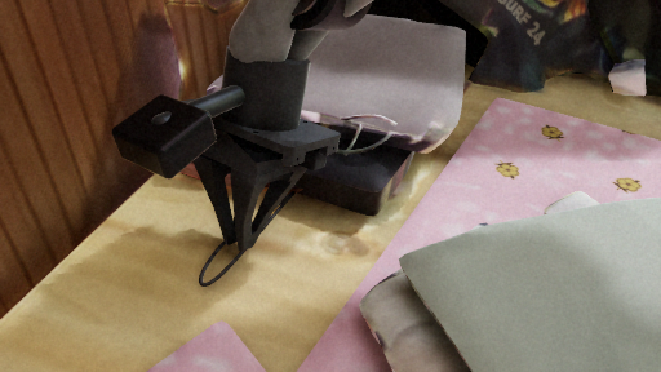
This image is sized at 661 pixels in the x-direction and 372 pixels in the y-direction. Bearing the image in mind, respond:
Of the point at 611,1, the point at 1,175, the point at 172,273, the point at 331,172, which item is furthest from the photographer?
the point at 611,1

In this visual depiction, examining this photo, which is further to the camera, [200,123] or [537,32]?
[537,32]

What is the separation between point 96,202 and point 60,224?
3.9 cm

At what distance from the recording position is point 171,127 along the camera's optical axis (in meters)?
0.324

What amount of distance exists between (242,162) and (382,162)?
137mm

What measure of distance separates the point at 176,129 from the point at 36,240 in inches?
7.18

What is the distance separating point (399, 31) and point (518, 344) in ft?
1.298

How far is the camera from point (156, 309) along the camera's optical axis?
0.404m

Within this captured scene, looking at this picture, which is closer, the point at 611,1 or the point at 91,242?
the point at 91,242

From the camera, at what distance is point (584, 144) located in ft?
1.822

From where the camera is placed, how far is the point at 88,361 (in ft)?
1.218

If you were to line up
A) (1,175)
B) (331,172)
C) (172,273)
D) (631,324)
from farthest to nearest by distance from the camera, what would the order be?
(331,172) > (172,273) > (1,175) > (631,324)

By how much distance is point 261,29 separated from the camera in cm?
35.1

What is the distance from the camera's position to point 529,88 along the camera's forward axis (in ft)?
2.104

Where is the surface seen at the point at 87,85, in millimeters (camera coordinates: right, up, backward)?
(-183, 75, -442)

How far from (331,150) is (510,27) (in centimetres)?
31.5

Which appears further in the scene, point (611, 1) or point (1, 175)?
point (611, 1)

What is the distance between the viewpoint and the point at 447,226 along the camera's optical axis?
1.517 feet

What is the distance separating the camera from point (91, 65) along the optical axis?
441 mm

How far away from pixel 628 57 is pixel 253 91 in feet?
1.455

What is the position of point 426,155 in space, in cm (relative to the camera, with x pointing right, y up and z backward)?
(9.0, 2.8, -54.8)

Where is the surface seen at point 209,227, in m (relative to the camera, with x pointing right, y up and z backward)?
(-0.097, -0.034, -0.469)

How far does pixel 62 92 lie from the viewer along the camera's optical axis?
420 millimetres
